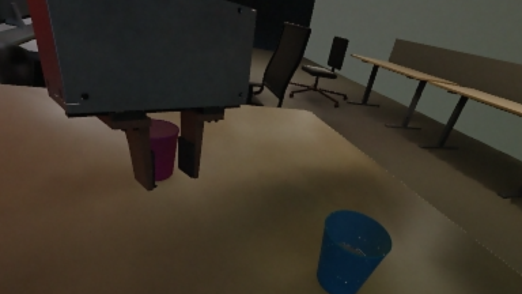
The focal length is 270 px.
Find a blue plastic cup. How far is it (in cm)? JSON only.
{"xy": [351, 247], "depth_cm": 34.2}
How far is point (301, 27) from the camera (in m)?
1.764
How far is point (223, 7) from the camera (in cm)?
21.0
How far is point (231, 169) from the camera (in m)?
0.510
